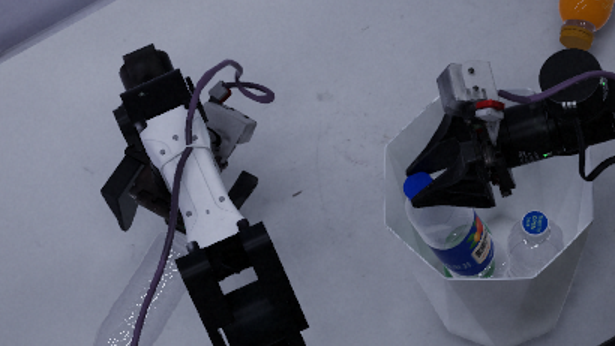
What depth would a depth sensor at the camera report for the spot at pixel 228,77? I need it in m. Format: JSON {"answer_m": 2.32}
What's the as-the-crow-flies distance from the spot at pixel 167,333 to the orange plastic bottle at 582,0? I need it in m. Format: JSON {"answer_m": 0.62}
which one closer to camera, the spot at pixel 53,81 or the spot at pixel 531,307? Format: JSON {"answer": "spot at pixel 531,307"}
distance from camera to the orange plastic bottle at 582,0? I need it in m. Format: JSON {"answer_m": 2.22}
Please estimate how far the spot at pixel 411,86 lies from the spot at pixel 531,307. I need it in m. Format: JSON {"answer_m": 0.41}
